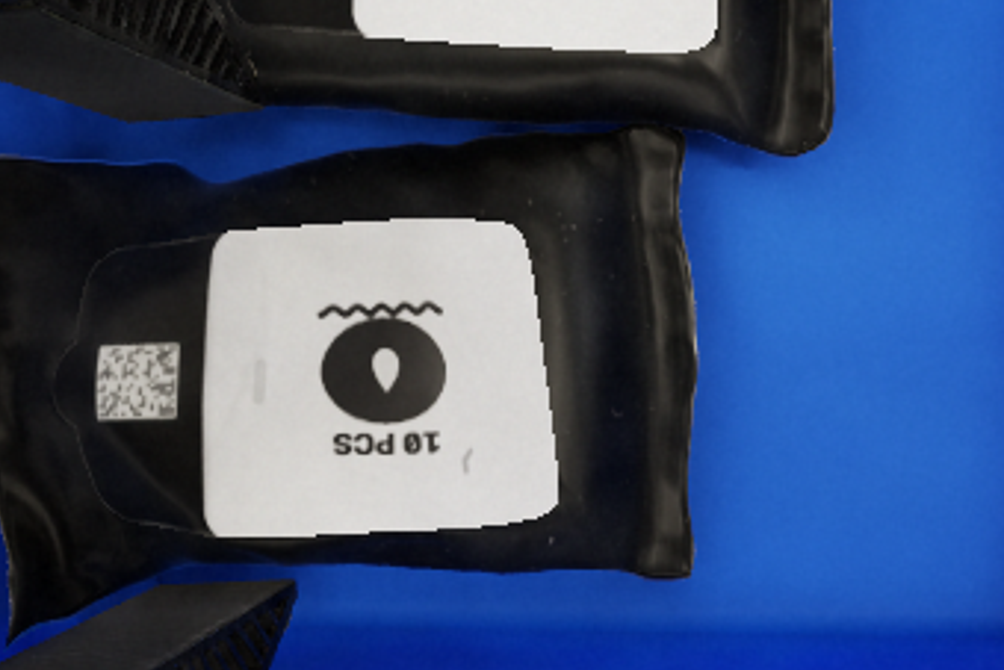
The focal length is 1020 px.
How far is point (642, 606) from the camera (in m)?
0.219
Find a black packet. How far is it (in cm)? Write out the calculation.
Pixel: (444, 361)
Edges: (317, 157), (351, 563)
Size in pixels = √((351 - 317)² + (563 - 157)²) = 407 px
Actual size ≈ 7.5 cm
Distance from the camera = focal length × actual size / size in pixels = 1020 × 7.5 / 407 = 18.8 cm
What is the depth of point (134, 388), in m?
0.178
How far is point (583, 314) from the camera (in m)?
0.190
